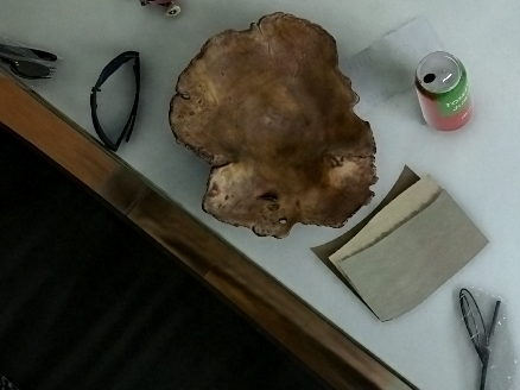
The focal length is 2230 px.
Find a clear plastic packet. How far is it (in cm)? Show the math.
Pixel: (489, 357)
Opposite edges: (456, 341), (511, 331)
Size in pixels = √((511 − 456)² + (341 − 331)²) = 56 px
Physical size ≈ 6.9 cm
Depth = focal length × physical size / size in pixels = 2230 × 6.9 / 56 = 274.8 cm
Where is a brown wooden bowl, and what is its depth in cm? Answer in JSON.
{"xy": [277, 93], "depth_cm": 288.6}
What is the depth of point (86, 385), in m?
3.000
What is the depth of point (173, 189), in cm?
286.8
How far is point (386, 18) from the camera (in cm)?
292.6
